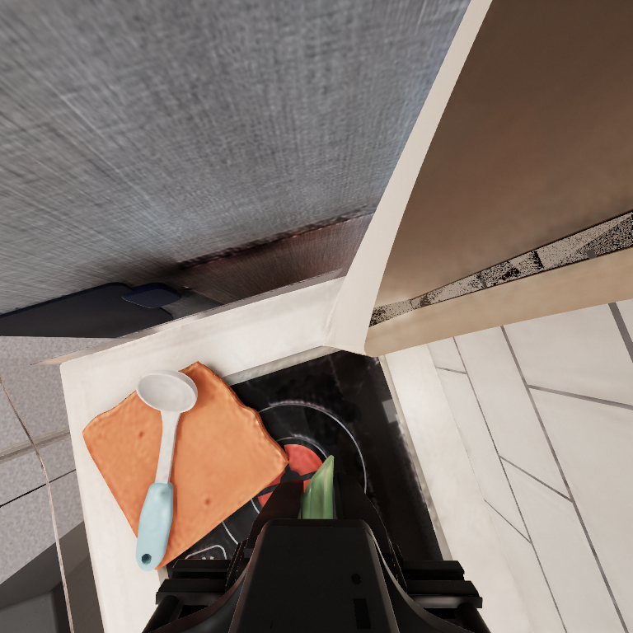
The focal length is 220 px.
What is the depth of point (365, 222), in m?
0.28
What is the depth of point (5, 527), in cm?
73.1
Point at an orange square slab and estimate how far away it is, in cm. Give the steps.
Position in the image: (236, 438)
Opposite edges: (172, 465), (276, 477)
Size in pixels = √((276 − 172)² + (477 − 465)²) = 105 px
Physical size ≈ 7.2 cm
Depth = focal length × physical size ÷ size in pixels = 220 × 7.2 ÷ 105 = 15.1 cm
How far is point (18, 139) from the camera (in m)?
0.10
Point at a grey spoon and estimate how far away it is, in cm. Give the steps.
Position in the image: (159, 513)
Opposite edges: (166, 369), (166, 546)
Size in pixels = 546 − 369 = 177 px
Physical size ≈ 11.6 cm
Depth = focal length × physical size ÷ size in pixels = 220 × 11.6 ÷ 177 = 14.4 cm
